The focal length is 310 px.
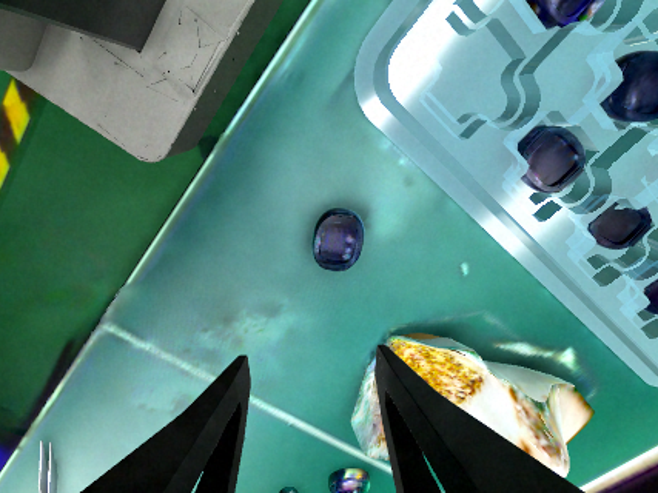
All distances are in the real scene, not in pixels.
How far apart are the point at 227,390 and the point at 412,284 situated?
0.363 feet

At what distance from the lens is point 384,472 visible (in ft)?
0.77

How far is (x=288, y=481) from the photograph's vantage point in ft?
0.77

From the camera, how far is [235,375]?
0.09 meters

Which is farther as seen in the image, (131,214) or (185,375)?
(131,214)

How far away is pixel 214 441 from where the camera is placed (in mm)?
74

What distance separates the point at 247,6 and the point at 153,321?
629 mm

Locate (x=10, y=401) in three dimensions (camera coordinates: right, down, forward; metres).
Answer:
(-1.345, 0.655, 1.295)

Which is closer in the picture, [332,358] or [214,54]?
[332,358]

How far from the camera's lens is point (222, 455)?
0.09m

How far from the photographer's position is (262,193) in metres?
0.14

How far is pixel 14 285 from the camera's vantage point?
3.501 ft

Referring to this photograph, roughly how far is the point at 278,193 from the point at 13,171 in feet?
3.96

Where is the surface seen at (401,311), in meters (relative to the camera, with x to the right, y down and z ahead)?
(0.041, 0.037, 0.171)

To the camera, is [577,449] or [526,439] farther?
[577,449]

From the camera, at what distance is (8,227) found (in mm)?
979

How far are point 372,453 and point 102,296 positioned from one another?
4.065 ft
